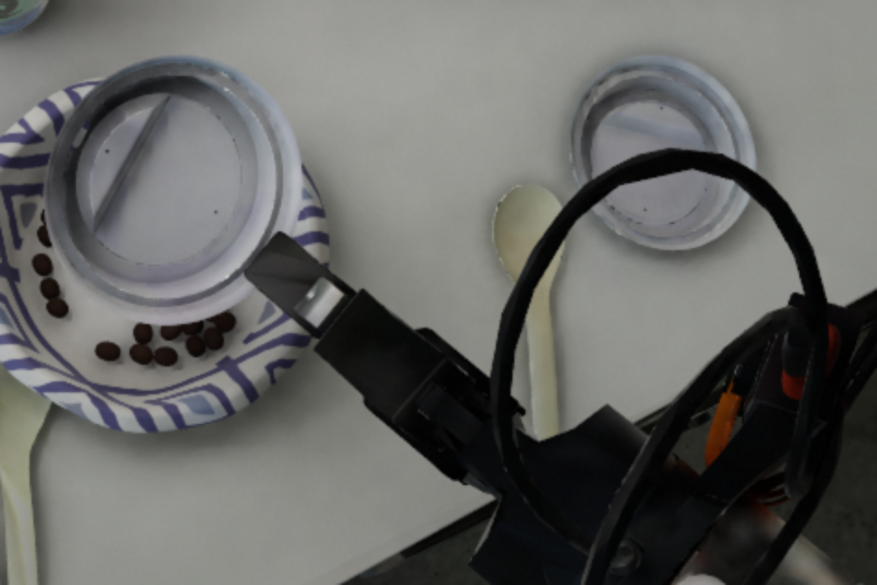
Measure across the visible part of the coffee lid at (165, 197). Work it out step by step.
True size ≈ 9.4 cm
Opposite edges: (92, 301), (250, 77)
Apparent size = √((250 - 92)² + (301 - 77)²) = 274 px
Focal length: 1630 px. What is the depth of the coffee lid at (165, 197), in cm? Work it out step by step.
Distance = focal length × true size / apparent size = 1630 × 9.4 / 274 = 55.9 cm
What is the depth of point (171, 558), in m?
0.679
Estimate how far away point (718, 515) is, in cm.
52.8
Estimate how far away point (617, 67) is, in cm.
76.0
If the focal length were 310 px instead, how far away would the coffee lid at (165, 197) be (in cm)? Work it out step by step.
Distance = focal length × true size / apparent size = 310 × 9.4 / 274 = 10.6 cm
